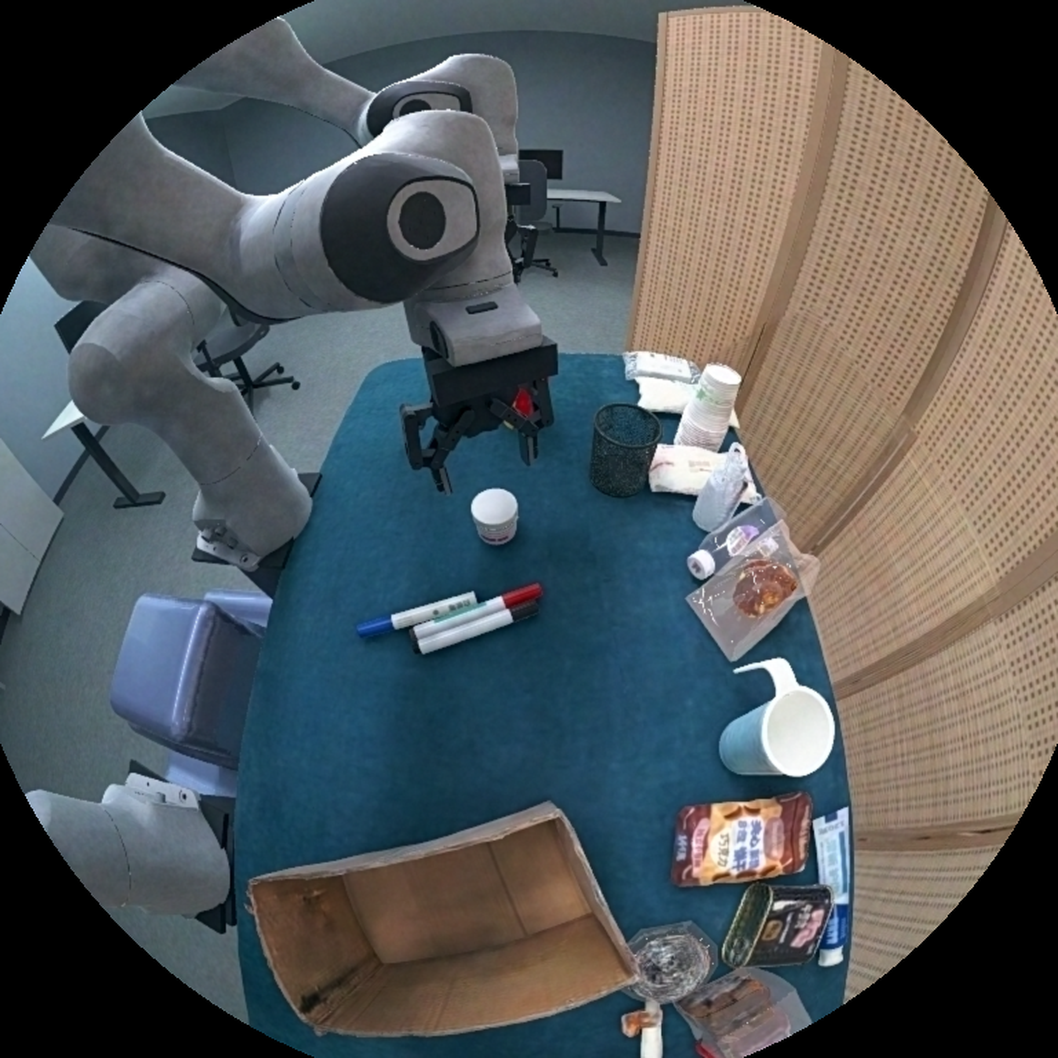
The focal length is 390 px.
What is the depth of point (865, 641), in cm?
83.3
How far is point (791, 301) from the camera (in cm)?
71.9
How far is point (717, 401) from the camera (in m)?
0.478
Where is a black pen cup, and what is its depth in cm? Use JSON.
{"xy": [628, 477], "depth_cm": 49.0}
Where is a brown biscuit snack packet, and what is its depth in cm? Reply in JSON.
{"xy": [732, 835], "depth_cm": 24.2}
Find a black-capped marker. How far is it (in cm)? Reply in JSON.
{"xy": [484, 624], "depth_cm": 40.4}
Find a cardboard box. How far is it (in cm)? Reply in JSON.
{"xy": [481, 905], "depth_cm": 24.2}
